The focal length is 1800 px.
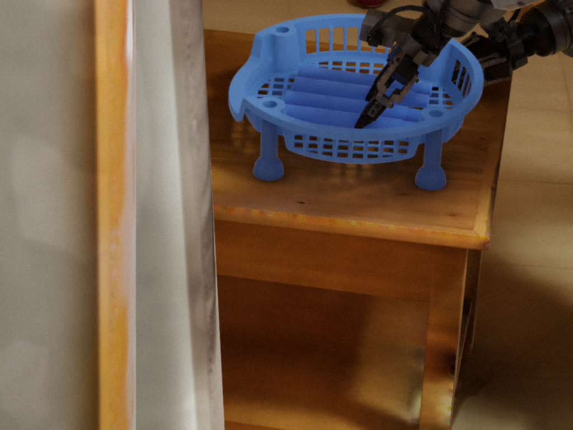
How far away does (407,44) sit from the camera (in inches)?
89.36

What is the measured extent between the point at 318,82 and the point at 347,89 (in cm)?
4.2

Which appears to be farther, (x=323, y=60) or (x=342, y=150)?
(x=323, y=60)

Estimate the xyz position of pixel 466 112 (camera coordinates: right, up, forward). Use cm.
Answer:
(23.1, 13.2, 230.6)

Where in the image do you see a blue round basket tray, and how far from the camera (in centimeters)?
(277, 64), 247.9 centimeters

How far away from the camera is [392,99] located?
7.488 ft

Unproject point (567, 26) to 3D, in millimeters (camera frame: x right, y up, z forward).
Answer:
(394, 264, 2516)

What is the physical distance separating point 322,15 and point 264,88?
0.148m

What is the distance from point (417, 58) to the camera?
2.265 m

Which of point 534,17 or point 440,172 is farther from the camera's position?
point 534,17

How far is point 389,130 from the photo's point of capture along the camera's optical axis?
2248mm

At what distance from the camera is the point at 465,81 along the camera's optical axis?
2.422 m

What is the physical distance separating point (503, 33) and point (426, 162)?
0.846 ft

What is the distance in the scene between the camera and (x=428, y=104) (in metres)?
2.414

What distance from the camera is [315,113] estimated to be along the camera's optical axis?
2358mm

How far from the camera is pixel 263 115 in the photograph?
228.4cm

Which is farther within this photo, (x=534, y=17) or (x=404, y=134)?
(x=534, y=17)

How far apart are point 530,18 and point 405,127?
36.8 centimetres
